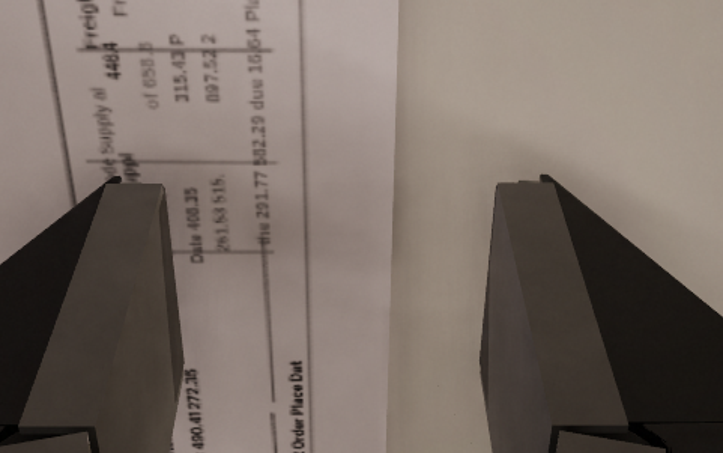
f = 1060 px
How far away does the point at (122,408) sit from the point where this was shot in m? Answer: About 0.093 m
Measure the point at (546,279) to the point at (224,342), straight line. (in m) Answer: About 0.063 m
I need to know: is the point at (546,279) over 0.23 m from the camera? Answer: No
